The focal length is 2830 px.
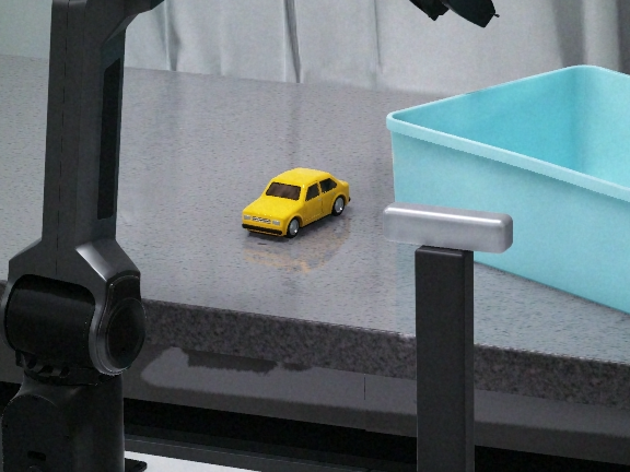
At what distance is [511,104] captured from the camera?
2.394 metres

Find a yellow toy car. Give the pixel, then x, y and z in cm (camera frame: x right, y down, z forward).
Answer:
(286, 202), at (-2.4, -2.8, 234.3)

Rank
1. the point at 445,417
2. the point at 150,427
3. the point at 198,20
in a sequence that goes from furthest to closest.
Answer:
the point at 198,20 → the point at 150,427 → the point at 445,417

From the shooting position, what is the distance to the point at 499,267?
2.244 meters

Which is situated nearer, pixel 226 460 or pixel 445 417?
pixel 445 417

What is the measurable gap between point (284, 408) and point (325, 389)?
4.0 centimetres

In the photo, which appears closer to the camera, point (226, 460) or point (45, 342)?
point (45, 342)

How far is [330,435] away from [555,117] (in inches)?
15.25

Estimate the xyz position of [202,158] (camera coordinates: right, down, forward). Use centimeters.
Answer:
(-10.1, -7.0, 256.2)

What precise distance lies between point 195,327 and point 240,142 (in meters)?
0.449

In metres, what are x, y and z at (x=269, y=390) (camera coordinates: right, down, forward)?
(-0.035, 0.120, 2.196)

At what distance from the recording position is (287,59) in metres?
2.809

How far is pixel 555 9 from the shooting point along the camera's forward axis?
268.5 centimetres

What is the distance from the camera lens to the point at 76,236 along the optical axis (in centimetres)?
202.5

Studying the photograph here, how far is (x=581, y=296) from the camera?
85.73 inches

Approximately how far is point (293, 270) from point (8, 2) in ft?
2.739

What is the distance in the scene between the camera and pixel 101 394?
6.735 feet

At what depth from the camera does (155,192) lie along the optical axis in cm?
246.7
